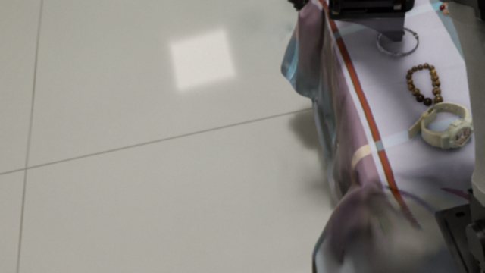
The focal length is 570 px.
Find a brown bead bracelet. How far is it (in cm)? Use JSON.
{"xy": [434, 78], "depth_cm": 78.5}
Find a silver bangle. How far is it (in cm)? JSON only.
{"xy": [395, 54], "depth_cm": 82.3}
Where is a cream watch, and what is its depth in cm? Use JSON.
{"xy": [455, 130], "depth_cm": 70.3}
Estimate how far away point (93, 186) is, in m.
1.308
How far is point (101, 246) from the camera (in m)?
1.224
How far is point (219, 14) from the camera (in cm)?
153.1
